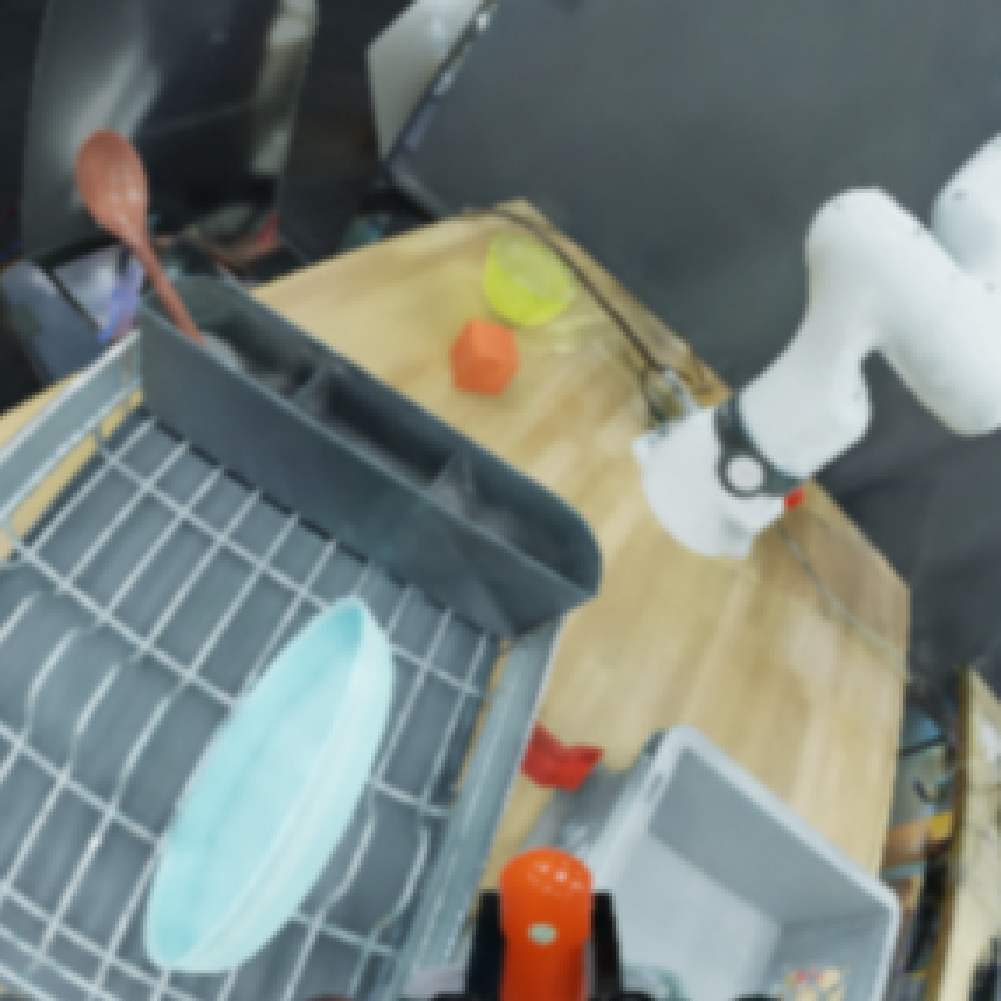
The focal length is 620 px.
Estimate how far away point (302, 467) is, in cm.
32.9
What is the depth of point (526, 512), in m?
0.379
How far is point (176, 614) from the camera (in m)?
0.317
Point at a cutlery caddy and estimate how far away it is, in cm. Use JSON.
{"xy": [425, 516], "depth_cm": 32.7}
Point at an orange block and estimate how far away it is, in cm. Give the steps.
Position in the image: (488, 365)
Endpoints: (476, 391), (492, 326)
Size in pixels = sqrt((492 - 476)^2 + (391 - 326)^2) = 67 px
Real size ≈ 6.6 cm
Depth = focal length * real size / size in pixels = 620 * 6.6 / 67 = 61.1 cm
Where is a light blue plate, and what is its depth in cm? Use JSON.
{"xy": [260, 876], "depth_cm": 13.8}
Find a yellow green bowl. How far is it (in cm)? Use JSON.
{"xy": [523, 274], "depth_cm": 74.4}
